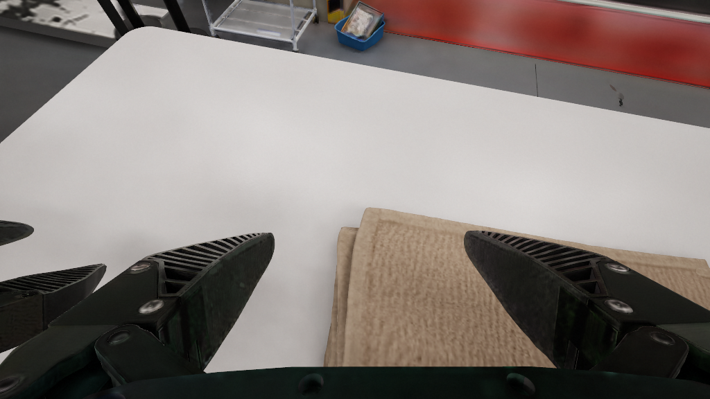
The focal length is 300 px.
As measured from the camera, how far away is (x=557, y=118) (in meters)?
0.447

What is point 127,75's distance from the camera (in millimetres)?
469

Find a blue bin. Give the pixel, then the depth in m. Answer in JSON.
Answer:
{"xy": [362, 47], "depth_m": 1.816}

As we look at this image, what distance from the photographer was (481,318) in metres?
0.256

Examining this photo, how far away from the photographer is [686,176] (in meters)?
0.397

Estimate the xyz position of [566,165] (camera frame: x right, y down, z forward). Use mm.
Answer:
(285, -46, 401)

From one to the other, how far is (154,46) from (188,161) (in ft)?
0.903

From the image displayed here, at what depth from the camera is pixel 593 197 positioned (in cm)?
37.6

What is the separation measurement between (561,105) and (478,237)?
454 mm

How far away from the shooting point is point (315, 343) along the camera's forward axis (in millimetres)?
282

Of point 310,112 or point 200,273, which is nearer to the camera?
point 200,273

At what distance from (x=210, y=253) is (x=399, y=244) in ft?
0.682

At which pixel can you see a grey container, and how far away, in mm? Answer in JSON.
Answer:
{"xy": [371, 27], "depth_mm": 1839}

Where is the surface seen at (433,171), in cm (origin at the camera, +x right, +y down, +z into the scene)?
(10.3, -3.7, 39.0)

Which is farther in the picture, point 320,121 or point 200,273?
point 320,121

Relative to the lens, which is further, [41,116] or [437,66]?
[437,66]

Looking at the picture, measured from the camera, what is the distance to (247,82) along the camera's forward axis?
0.469m

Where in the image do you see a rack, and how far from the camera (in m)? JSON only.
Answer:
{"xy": [292, 18], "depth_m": 1.634}

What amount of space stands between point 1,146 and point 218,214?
0.317m

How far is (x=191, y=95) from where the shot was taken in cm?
45.0
